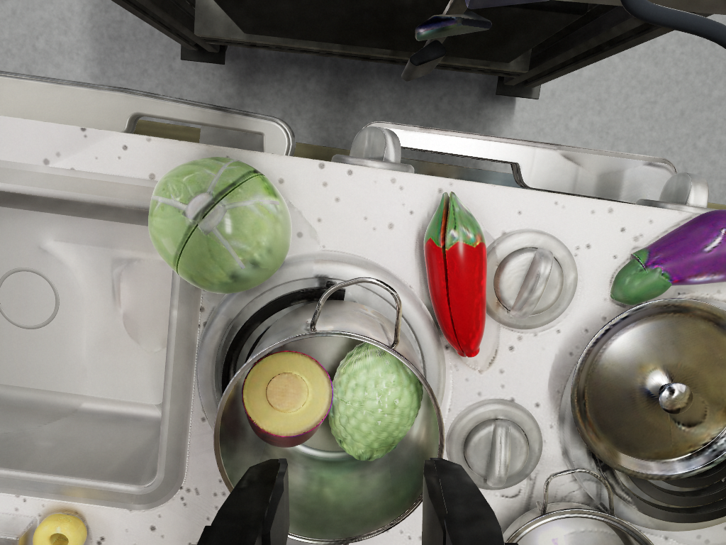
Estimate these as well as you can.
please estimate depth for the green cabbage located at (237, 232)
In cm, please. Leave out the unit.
23.4
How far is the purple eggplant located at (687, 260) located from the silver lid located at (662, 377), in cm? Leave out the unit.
6.0
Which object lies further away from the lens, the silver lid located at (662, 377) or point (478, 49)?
point (478, 49)
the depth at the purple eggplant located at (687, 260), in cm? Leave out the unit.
28.3
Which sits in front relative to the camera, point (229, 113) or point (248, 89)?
point (229, 113)
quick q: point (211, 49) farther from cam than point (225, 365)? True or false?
true
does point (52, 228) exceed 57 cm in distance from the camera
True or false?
false
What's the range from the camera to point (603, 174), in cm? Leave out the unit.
41.2
